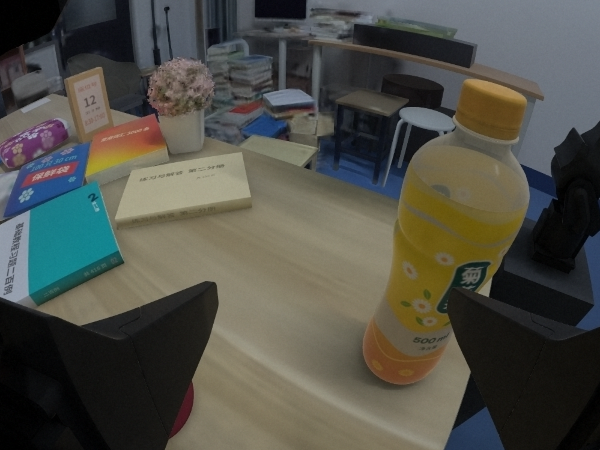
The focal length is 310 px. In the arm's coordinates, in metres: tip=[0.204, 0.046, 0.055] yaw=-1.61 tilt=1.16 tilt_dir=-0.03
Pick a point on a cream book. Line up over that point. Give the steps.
Cream book: at (221, 172)
Spot straight below the gripper: (321, 414)
Gap right in the image ≈ -0.146 m
Gap up in the image ≈ 0.310 m
Image right, in the arm's axes = (cos(yaw), sin(yaw)) = (cos(-1.61), sin(-1.61)) = (-0.039, -0.999)
Image up, in the arm's axes = (-sin(yaw), cos(yaw)) = (0.999, -0.039)
Move = gap right × image right + gap up × image up = -0.146 × (-0.039, -0.999) + 0.310 × (0.999, -0.039) = (0.315, 0.134) m
Goal = tip + move = (0.204, 0.046) + (0.315, 0.134) = (0.519, 0.180) m
Distance to move = √(0.315² + 0.134²) = 0.342 m
Lined up before moving (within 0.02 m)? 0.342 ≥ 0.02, so no
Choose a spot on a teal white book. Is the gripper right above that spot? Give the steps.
Teal white book: at (43, 255)
Spot straight below the gripper: (321, 414)
Gap right in the image ≈ -0.339 m
Gap up in the image ≈ 0.113 m
Image right, in the arm's axes = (cos(yaw), sin(yaw)) = (cos(-1.61), sin(-1.61)) = (-0.039, -0.999)
Image up, in the arm's axes = (-sin(yaw), cos(yaw)) = (0.999, -0.039)
Move = gap right × image right + gap up × image up = -0.339 × (-0.039, -0.999) + 0.113 × (0.999, -0.039) = (0.126, 0.334) m
Goal = tip + move = (0.204, 0.046) + (0.126, 0.334) = (0.330, 0.380) m
Distance to move = √(0.126² + 0.334²) = 0.357 m
Lined up (within 0.02 m)? 0.357 ≥ 0.02, so no
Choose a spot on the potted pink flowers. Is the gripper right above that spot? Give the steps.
Potted pink flowers: at (180, 100)
Spot straight below the gripper: (321, 414)
Gap right in the image ≈ -0.227 m
Gap up in the image ≈ 0.379 m
Image right, in the arm's axes = (cos(yaw), sin(yaw)) = (cos(-1.61), sin(-1.61)) = (-0.039, -0.999)
Image up, in the arm's axes = (-sin(yaw), cos(yaw)) = (0.999, -0.039)
Move = gap right × image right + gap up × image up = -0.227 × (-0.039, -0.999) + 0.379 × (0.999, -0.039) = (0.387, 0.212) m
Goal = tip + move = (0.204, 0.046) + (0.387, 0.212) = (0.591, 0.258) m
Distance to move = √(0.387² + 0.212²) = 0.441 m
Lined up (within 0.02 m)? 0.441 ≥ 0.02, so no
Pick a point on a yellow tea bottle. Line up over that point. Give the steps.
Yellow tea bottle: at (472, 216)
Spot straight below the gripper: (321, 414)
Gap right in the image ≈ 0.053 m
Gap up in the image ≈ 0.022 m
Image right, in the arm's axes = (cos(yaw), sin(yaw)) = (cos(-1.61), sin(-1.61)) = (-0.039, -0.999)
Image up, in the arm's axes = (-sin(yaw), cos(yaw)) = (0.999, -0.039)
Move = gap right × image right + gap up × image up = 0.053 × (-0.039, -0.999) + 0.022 × (0.999, -0.039) = (0.020, -0.054) m
Goal = tip + move = (0.204, 0.046) + (0.020, -0.054) = (0.224, -0.008) m
Distance to move = √(0.020² + (-0.054)²) = 0.058 m
Lined up before moving (within 0.02 m)? 0.058 ≥ 0.02, so no
